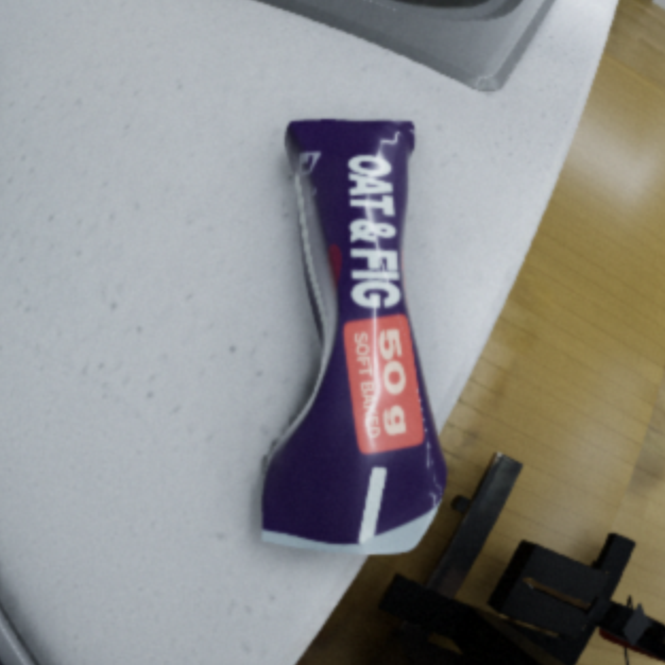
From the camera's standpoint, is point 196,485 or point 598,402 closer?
point 196,485

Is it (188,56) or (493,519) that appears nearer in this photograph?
(188,56)

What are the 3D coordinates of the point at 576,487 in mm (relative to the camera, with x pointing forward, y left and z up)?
(935, -558, -383)

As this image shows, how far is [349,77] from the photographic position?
0.183 meters

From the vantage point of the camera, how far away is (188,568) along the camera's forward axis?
12.7cm

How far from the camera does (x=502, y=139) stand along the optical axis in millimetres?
176

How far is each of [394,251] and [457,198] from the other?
5.3 centimetres

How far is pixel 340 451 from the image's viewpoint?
0.115 metres

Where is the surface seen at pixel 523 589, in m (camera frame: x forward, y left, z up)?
(0.711, -0.335, -0.489)

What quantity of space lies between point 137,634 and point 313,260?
5.42 inches

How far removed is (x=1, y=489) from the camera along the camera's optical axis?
5.10 inches

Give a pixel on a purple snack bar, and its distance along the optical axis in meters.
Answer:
(351, 173), 0.141 meters

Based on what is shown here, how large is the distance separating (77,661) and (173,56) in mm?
257

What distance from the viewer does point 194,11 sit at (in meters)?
0.196

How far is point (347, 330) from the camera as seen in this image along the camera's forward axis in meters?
0.118

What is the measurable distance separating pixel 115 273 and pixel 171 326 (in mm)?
31

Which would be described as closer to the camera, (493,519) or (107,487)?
(107,487)

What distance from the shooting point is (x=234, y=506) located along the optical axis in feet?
0.438
